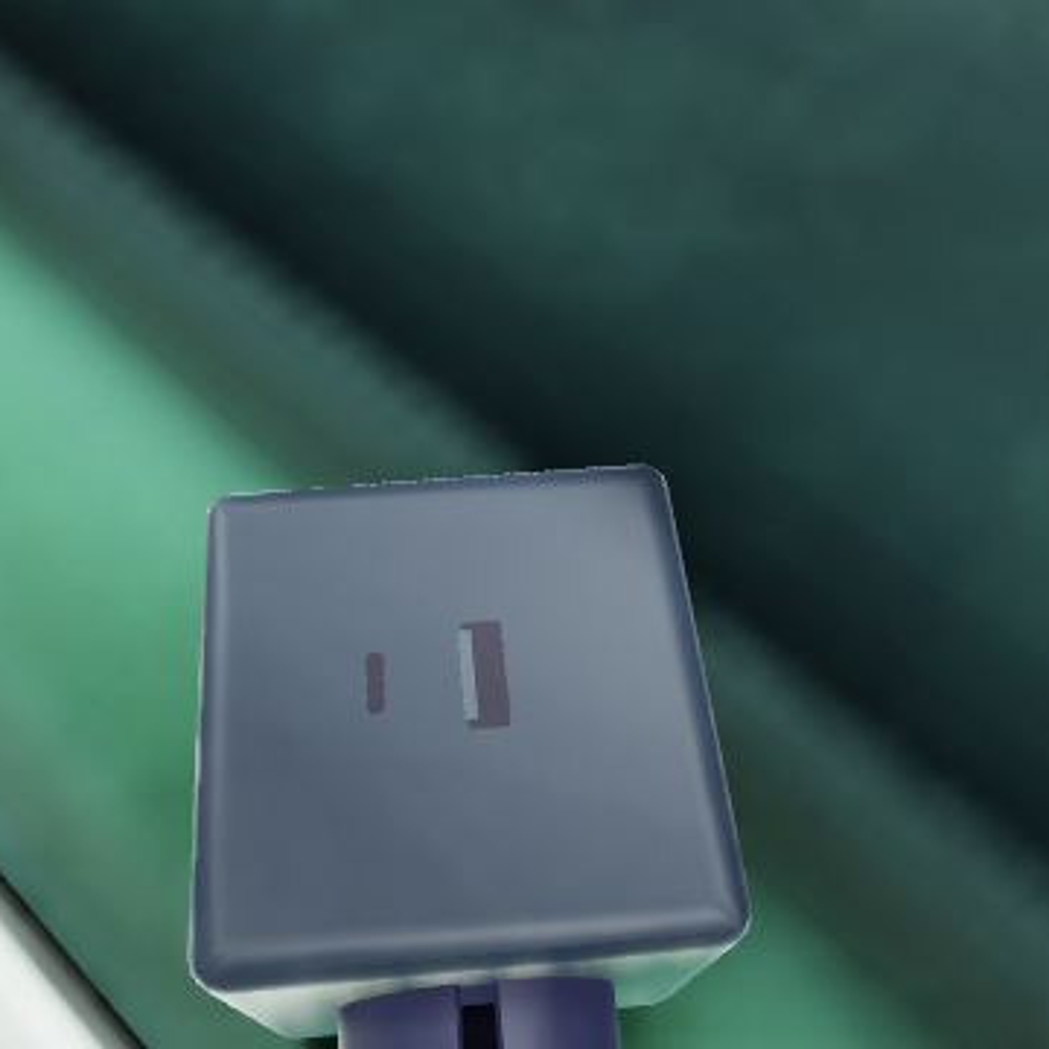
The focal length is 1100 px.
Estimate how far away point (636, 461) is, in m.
0.205
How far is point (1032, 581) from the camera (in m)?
0.193
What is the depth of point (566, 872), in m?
0.111
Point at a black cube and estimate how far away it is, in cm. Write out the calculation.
Pixel: (496, 683)
Edge pixels: (195, 757), (722, 757)
Size in pixels = 722 − 195 = 527 px
Physical size ≈ 5.6 cm
Distance = focal length × physical size ÷ size in pixels = 1100 × 5.6 ÷ 527 = 11.7 cm
